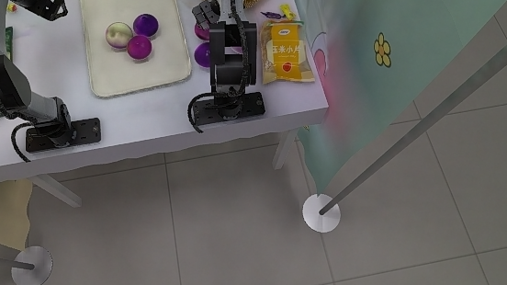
What's the distance to the yellow food bag from the camera position? Tell me briefly.
=> The z-distance from the camera to the yellow food bag is 1.26 metres.
Planning a pinch grasp on the yellow food bag: how wide is it? Tell me briefly.
=> The yellow food bag measures 0.13 metres across.
